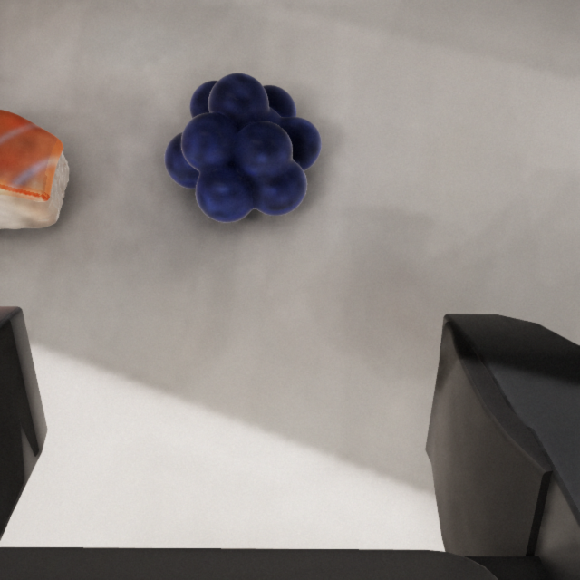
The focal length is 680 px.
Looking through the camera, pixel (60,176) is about 20 centimetres away.
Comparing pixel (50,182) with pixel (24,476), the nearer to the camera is pixel (24,476).
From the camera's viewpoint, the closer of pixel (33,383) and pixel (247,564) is pixel (247,564).
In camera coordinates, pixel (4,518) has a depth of 8 centimetres.
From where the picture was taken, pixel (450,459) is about 7 centimetres away.
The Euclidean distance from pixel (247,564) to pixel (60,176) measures 20 centimetres.
